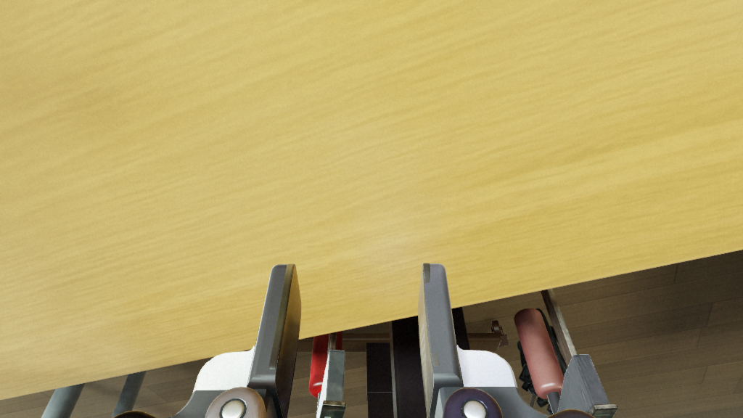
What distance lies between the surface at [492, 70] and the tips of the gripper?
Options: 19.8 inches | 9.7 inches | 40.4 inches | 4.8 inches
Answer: 4.8 inches
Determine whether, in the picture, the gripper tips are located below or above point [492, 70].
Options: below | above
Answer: below
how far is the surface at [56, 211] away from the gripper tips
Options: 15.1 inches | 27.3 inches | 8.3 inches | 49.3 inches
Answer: 8.3 inches
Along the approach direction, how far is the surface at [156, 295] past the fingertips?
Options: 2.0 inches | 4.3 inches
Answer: 4.3 inches
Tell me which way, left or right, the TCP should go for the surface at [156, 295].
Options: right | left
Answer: left
